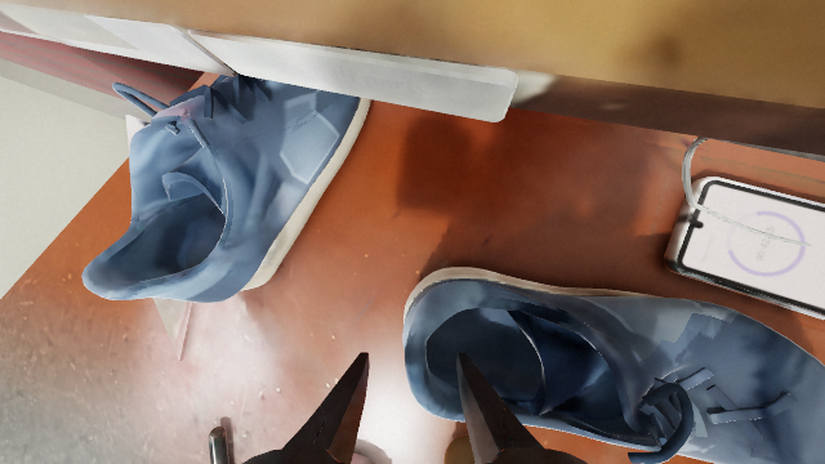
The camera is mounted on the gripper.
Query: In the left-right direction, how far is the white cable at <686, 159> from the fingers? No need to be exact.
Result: right: 13 cm
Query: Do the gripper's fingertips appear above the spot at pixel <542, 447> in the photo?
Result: yes
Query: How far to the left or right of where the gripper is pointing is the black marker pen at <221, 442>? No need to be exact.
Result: left: 19 cm
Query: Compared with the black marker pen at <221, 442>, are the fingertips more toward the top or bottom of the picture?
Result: top
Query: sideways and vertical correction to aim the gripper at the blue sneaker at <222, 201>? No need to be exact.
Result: left: 14 cm and up: 6 cm
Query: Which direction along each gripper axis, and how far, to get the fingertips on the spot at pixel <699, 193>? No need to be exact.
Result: right: 22 cm, up: 7 cm and forward: 9 cm
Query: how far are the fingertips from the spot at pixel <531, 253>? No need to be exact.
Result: ~15 cm
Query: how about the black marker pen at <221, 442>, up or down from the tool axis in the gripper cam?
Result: down
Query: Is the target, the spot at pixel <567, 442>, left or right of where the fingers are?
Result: right
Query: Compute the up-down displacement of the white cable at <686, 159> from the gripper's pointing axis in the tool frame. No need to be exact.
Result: up: 10 cm
